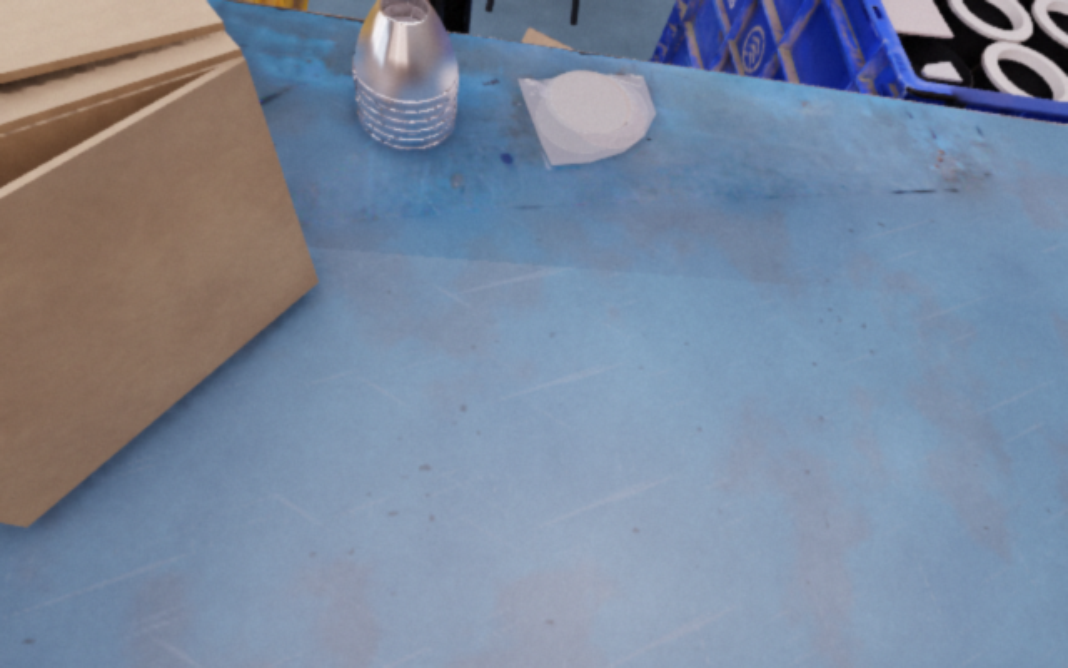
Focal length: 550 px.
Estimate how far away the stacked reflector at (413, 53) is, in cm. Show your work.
Actual span ≈ 6.4 cm
Edge pixels: (353, 53), (453, 53)
Span in pixels = 453 − 353 = 100 px
Depth = focal length × actual span ÷ span in pixels = 550 × 6.4 ÷ 100 = 35.2 cm
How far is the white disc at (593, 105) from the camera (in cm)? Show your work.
Actual span ≈ 6.7 cm
Edge pixels: (545, 89), (625, 116)
Span in pixels = √((625 − 545)² + (116 − 89)²) = 84 px
Depth = focal length × actual span ÷ span in pixels = 550 × 6.7 ÷ 84 = 43.9 cm
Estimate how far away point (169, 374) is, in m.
0.268
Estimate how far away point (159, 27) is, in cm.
18.2
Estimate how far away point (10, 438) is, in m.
0.212
